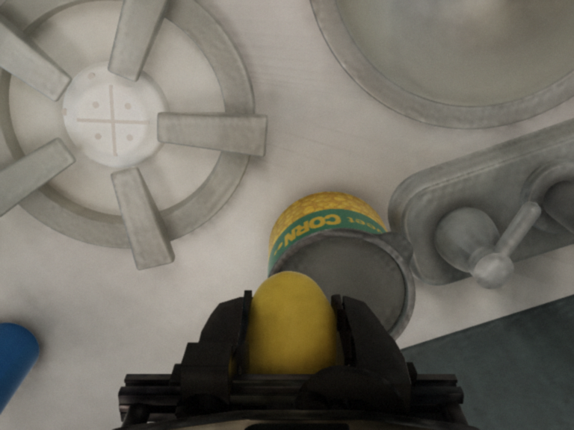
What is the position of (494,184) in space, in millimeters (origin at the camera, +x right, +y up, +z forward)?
(99, 14, 269)

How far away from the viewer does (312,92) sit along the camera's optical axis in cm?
26.7

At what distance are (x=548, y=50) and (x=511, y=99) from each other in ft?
0.126

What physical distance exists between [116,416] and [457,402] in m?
0.234

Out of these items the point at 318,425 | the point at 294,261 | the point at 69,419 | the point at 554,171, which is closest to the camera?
the point at 318,425

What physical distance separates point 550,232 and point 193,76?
186 millimetres

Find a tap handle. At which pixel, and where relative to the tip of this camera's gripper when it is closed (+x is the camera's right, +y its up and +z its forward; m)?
(455,239), offset (0.074, 0.028, 0.046)

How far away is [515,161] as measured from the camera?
26.5 cm

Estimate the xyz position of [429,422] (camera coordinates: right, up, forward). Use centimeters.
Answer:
(3.7, -5.3, 14.4)

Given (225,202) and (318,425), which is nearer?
(318,425)

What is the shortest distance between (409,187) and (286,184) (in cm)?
6.1

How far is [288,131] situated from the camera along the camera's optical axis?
0.896 feet

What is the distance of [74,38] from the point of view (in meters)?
0.255

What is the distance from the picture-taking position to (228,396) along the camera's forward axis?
15.8cm

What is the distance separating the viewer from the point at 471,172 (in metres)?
0.268

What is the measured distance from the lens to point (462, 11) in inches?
12.08

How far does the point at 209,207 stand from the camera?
274 mm
